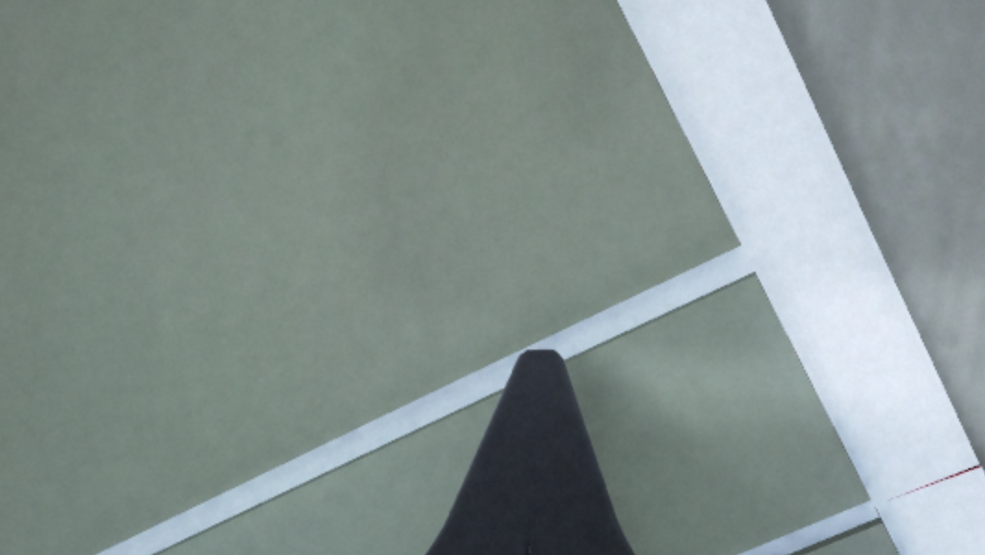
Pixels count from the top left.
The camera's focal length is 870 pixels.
Which is closer to the hand's fingertips, the surface at (x=586, y=313) or the surface at (x=542, y=67)? Use a full sentence.
Between the surface at (x=586, y=313) and the surface at (x=542, y=67), my fingertips are closest to the surface at (x=586, y=313).
